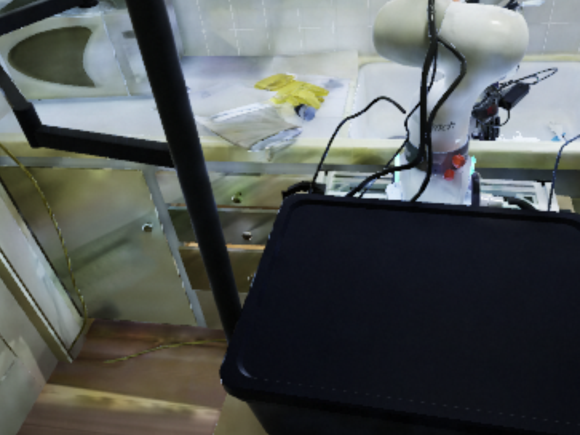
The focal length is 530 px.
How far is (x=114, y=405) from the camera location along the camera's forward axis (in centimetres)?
191.0

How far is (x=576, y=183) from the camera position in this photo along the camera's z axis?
129.3 cm

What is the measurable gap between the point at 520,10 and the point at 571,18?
0.690 ft

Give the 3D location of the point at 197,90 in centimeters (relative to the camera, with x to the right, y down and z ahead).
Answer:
(-29.1, -40.0, 167.3)

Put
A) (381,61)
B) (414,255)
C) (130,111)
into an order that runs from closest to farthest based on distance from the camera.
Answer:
1. (414,255)
2. (130,111)
3. (381,61)

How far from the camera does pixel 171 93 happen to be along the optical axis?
0.53 meters

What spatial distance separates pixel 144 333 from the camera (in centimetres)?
213.5

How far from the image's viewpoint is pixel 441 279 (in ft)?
2.48

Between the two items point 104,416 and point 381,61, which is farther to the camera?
point 104,416

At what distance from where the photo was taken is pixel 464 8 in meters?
0.81

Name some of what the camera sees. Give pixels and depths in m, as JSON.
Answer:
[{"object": "quilted cloth", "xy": [264, 135], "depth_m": 1.355}, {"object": "yellow gloves", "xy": [286, 83], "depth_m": 1.580}]

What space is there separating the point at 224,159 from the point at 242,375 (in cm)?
84.9

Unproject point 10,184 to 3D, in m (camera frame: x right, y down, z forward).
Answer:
(-0.856, -0.101, 1.658)

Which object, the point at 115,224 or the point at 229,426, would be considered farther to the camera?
the point at 115,224

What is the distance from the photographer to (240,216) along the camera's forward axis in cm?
155.9

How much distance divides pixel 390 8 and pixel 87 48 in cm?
103.4

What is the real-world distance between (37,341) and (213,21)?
1292mm

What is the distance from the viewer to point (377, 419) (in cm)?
63.8
